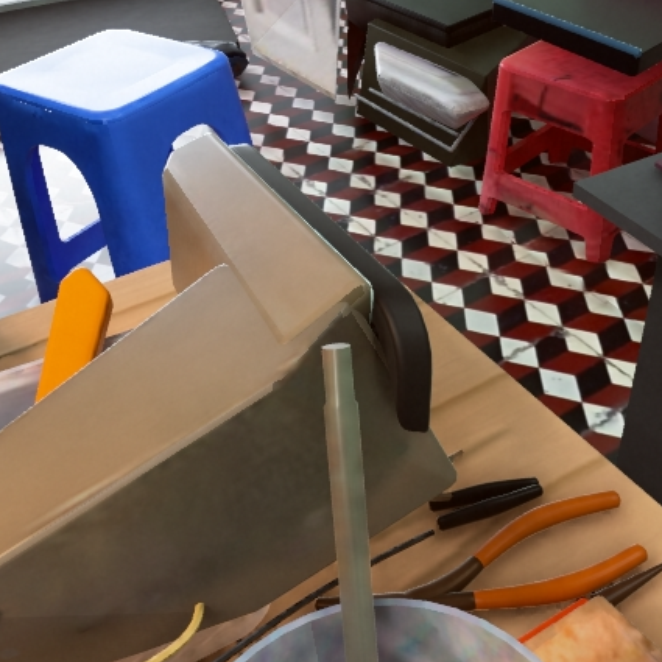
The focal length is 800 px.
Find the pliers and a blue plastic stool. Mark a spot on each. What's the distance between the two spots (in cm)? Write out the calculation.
Pliers: at (452, 591), depth: about 34.1 cm
Blue plastic stool: at (142, 84), depth: about 117.6 cm
Difference in the image plane: about 62.5 cm
Depth difference = 117.6 - 34.1 = 83.5 cm
Total distance = sqrt(difference in the image plane^2 + depth difference^2) = sqrt(62.5^2 + 83.5^2) = 104.3 cm
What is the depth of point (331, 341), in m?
0.23
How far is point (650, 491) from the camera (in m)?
0.76
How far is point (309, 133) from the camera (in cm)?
201.2
